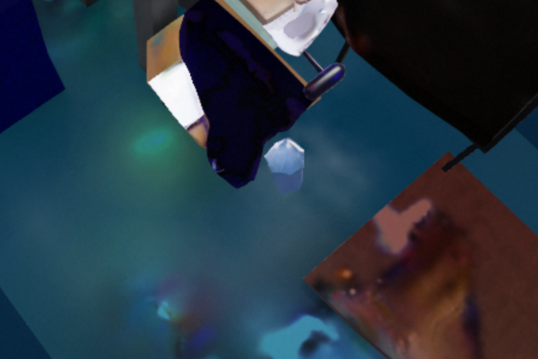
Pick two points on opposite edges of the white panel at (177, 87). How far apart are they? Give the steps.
Physical size ≈ 25.6 cm
Endpoints: (164, 70), (199, 117)
Apparent size = √((199 − 164)² + (117 − 70)²) = 59 px
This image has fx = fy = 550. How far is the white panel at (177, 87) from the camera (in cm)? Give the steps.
Distance from the camera = focal length × physical size ÷ apparent size = 550 × 25.6 ÷ 59 = 238.6 cm
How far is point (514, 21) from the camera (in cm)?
221.4
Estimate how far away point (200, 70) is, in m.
2.283
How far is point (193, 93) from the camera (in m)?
2.266
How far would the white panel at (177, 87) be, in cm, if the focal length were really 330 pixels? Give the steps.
Distance from the camera = focal length × physical size ÷ apparent size = 330 × 25.6 ÷ 59 = 143.2 cm
